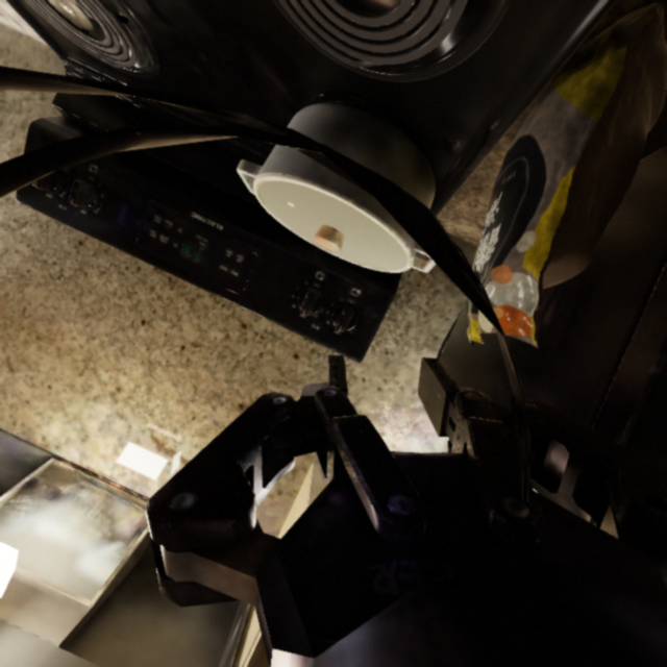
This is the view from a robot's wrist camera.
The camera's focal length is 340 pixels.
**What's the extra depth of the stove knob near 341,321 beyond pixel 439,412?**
Approximately 473 millimetres

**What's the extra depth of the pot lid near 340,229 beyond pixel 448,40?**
Approximately 178 millimetres

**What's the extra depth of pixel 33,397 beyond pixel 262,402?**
Approximately 623 millimetres

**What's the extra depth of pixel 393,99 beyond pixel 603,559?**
Approximately 298 millimetres

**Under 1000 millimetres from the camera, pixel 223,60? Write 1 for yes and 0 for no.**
1

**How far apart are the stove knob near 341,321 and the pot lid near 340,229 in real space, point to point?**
Approximately 194 millimetres

